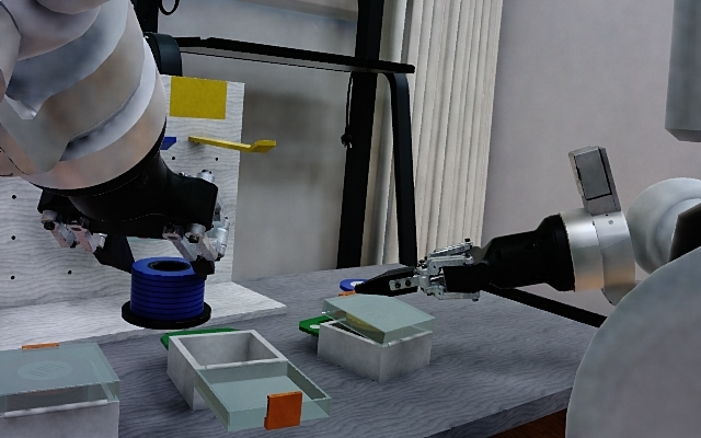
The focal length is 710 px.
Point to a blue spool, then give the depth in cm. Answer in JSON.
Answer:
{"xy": [159, 306], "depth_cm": 46.4}

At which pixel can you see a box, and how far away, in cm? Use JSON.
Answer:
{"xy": [226, 383], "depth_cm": 53.7}

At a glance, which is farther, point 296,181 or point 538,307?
point 538,307

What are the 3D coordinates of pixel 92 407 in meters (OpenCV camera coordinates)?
(-0.165, 0.121, 0.456)

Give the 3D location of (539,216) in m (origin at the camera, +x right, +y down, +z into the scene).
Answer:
(0.488, -0.007, 1.840)

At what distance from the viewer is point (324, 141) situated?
172.9cm

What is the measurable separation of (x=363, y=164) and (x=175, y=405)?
44.30 inches

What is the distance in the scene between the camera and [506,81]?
74.95 inches

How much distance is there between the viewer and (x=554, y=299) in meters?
1.814

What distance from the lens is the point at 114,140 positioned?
273 millimetres

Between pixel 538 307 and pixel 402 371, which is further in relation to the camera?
pixel 538 307

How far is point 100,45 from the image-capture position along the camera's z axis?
0.822 ft

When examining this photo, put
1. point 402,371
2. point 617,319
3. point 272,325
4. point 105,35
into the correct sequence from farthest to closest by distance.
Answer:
point 272,325, point 402,371, point 105,35, point 617,319

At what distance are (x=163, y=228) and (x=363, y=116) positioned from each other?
124.4 cm

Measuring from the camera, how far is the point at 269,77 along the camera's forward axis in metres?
1.595

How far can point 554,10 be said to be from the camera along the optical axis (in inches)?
70.29

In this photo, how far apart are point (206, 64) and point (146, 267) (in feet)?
3.564

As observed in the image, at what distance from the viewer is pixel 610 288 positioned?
633 millimetres

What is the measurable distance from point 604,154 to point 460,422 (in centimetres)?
25.8
